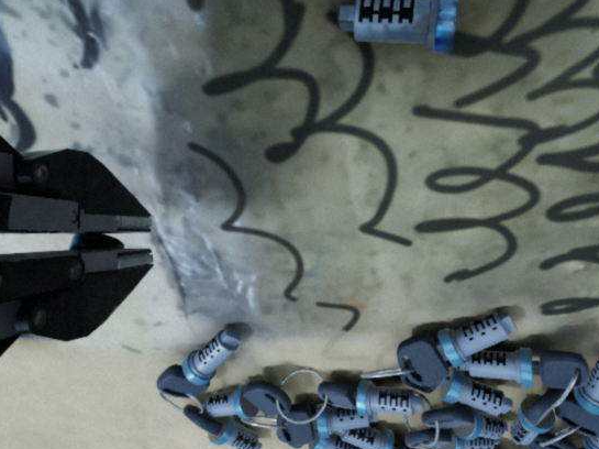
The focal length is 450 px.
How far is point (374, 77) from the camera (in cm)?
15.1
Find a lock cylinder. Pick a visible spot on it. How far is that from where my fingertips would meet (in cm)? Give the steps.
Where the fingertips would meet: pixel (110, 240), depth: about 15.8 cm
Lock cylinder: pixel (392, 19), depth: about 12.7 cm
Ahead = object depth - fingertip depth = 12.7 - 15.8 = -3.1 cm
Right of the fingertips: about 9.5 cm
Down from the fingertips: about -6.4 cm
Total distance = sqrt(ahead^2 + right^2 + down^2) = sqrt((-3.1)^2 + 9.5^2 + (-6.4)^2) = 11.9 cm
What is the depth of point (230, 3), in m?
0.141
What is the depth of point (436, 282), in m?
0.202
